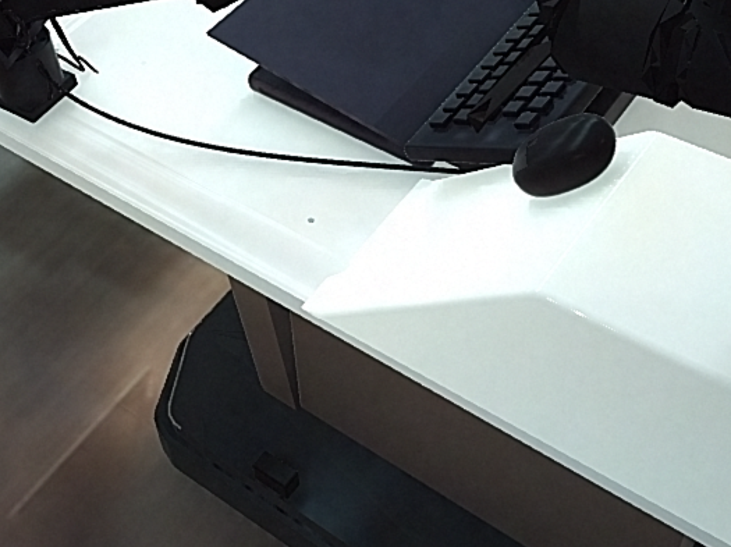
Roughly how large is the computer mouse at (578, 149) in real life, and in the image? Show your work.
Real size ≈ 6.8 cm
Endpoints: (512, 176), (615, 135)
Size in the image = √((615 − 512)² + (176 − 135)²) = 111 px
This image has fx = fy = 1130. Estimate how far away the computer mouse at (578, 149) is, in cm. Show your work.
Depth = focal length × real size ÷ size in the image = 1130 × 6.8 ÷ 111 = 69.2 cm
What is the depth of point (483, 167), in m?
0.873
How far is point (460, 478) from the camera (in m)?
1.289
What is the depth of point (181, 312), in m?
1.758
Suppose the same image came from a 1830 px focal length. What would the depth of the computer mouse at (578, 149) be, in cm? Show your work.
Depth = focal length × real size ÷ size in the image = 1830 × 6.8 ÷ 111 = 112.1 cm
